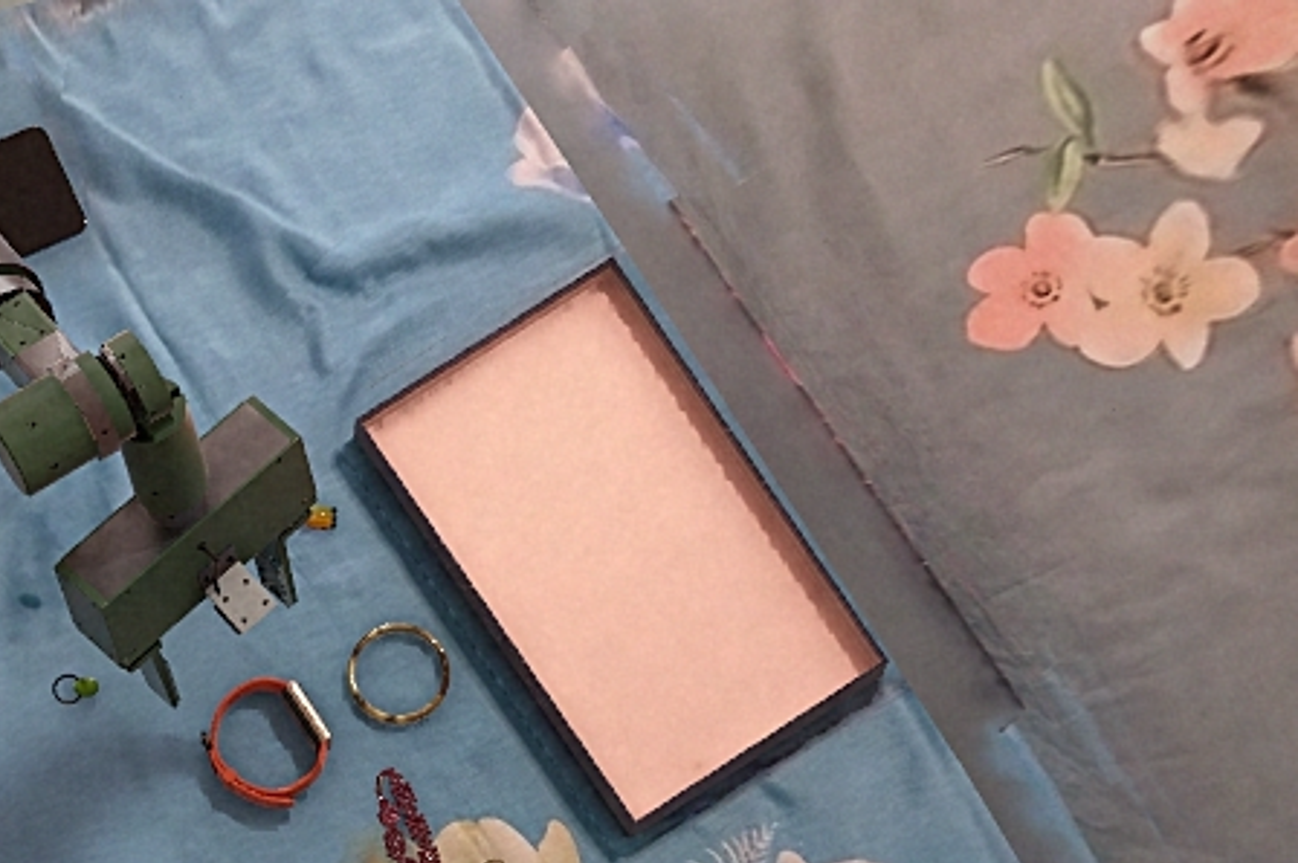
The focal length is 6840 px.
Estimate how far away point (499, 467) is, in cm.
417.4
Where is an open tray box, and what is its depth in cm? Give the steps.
Location: (679, 540)
Edge pixels: (481, 341), (761, 753)
Size in the image = √((761 − 481)² + (753 − 341)²) = 498 px
Real size ≈ 30.9 cm
Depth = focal length × real size ÷ size in the image = 6840 × 30.9 ÷ 498 = 424.4 cm
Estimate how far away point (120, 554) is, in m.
3.859
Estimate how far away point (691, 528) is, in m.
4.162
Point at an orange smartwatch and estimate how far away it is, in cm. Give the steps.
Location: (308, 728)
Edge pixels: (223, 698), (309, 784)
Size in the image = √((309 − 223)² + (784 − 698)²) = 122 px
Real size ≈ 7.5 cm
Depth = focal length × real size ÷ size in the image = 6840 × 7.5 ÷ 122 = 420.5 cm
